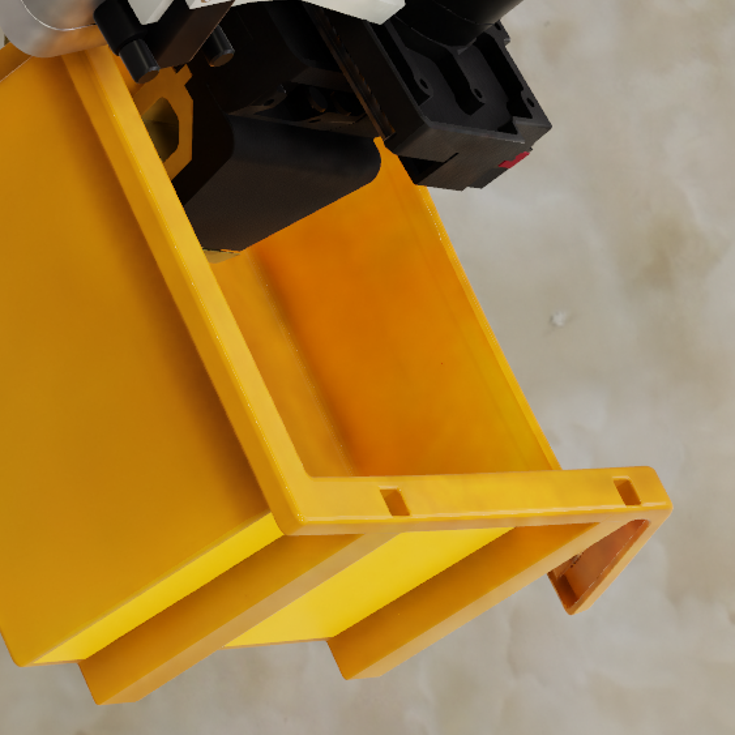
### how much farther is the spot at x=538, y=29 compared to the orange bin located at x=236, y=461
Roughly is fine. Reply in plain English.
The spot at x=538, y=29 is 0.41 m farther back.

### Give the depth of the spot at x=642, y=550 relative to the camera. Roughly is fine. Reply in plain English.
The spot at x=642, y=550 sits about 1.26 m away.

### in the picture how much farther away the spot at x=95, y=708 is than the spot at x=144, y=582
Roughly is fine. Reply in plain English.
0.30 m, approximately.

